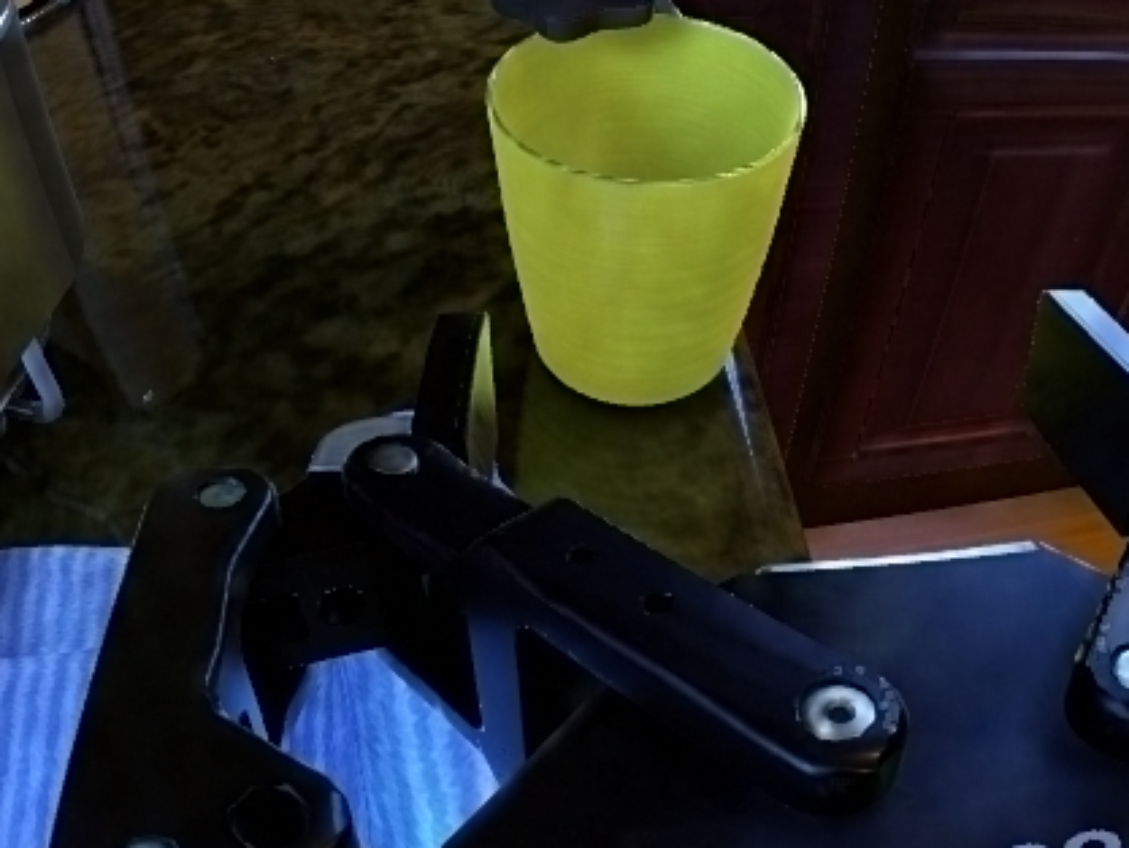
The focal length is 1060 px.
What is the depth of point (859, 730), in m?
0.069
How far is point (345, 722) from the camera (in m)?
0.195
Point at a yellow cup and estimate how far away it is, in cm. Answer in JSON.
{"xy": [602, 166], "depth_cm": 30.1}
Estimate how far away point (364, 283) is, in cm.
32.0
